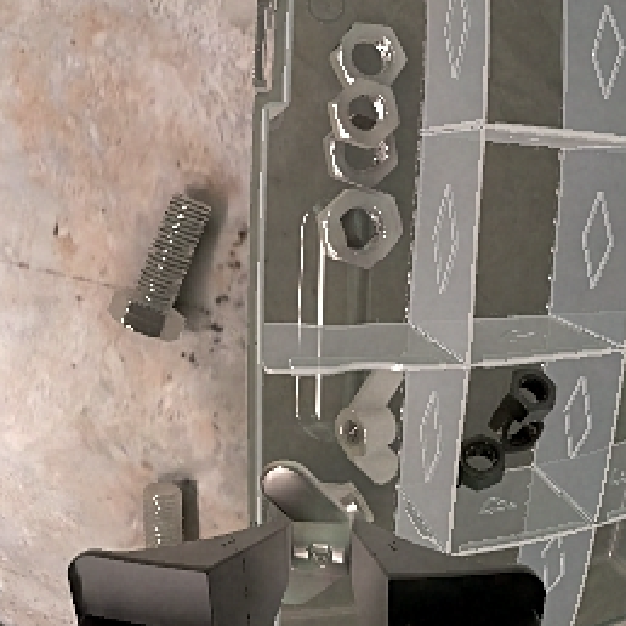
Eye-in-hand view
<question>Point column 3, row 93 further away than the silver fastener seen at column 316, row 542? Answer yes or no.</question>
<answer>Yes.</answer>
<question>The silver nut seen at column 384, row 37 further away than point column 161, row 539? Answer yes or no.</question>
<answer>No.</answer>
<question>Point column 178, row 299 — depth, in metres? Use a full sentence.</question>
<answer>In camera coordinates, point column 178, row 299 has a depth of 0.223 m.</answer>
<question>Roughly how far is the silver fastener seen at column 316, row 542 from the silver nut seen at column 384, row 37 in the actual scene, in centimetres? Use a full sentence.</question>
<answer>The distance from the silver fastener seen at column 316, row 542 to the silver nut seen at column 384, row 37 is 16.6 cm.</answer>
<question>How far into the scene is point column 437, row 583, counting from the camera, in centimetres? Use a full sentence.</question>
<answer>The range from the camera to point column 437, row 583 is 10.0 cm.</answer>
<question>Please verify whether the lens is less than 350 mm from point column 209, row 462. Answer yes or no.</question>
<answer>Yes.</answer>
